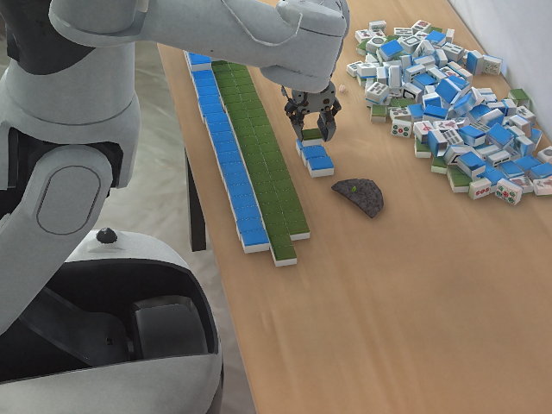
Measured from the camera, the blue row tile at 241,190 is 1.70 metres away.
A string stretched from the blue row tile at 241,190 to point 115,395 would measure 0.49 metres.
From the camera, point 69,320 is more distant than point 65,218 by 0.38 metres.
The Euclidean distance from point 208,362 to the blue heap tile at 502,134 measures 0.75 metres.
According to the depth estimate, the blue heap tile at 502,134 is 1.80 metres from the camera.
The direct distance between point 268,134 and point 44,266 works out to 0.49 metres.
